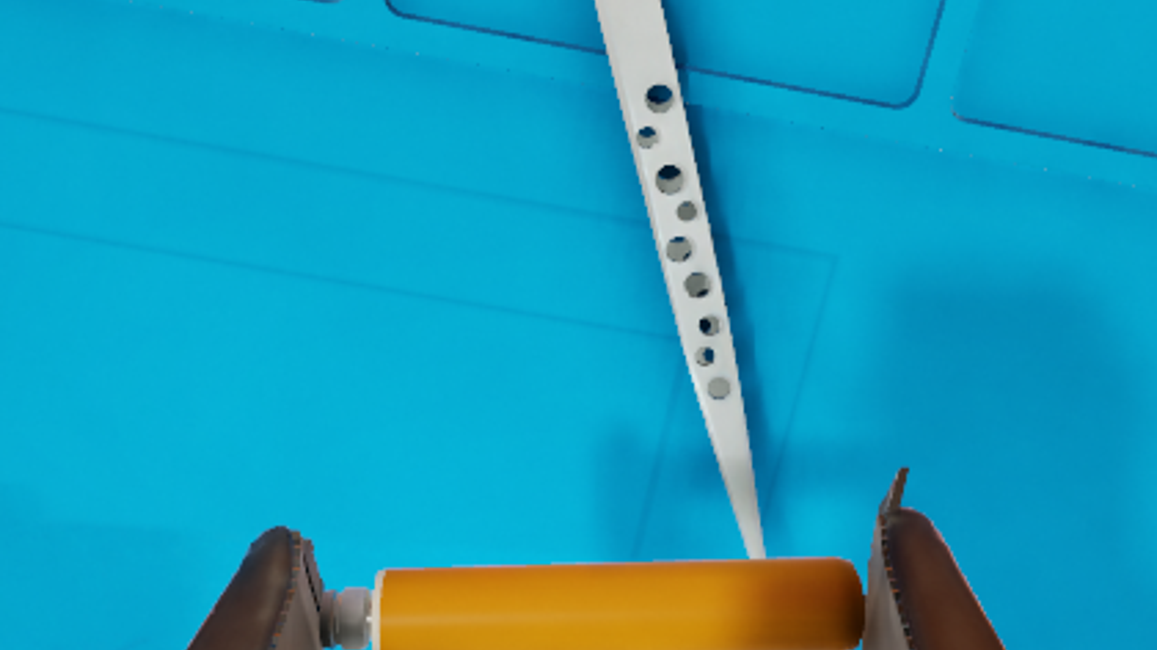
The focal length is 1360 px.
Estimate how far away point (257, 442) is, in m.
0.219
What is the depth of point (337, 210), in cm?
20.7
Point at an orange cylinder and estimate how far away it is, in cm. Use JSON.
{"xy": [827, 590], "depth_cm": 11.6}
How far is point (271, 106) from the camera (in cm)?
20.1
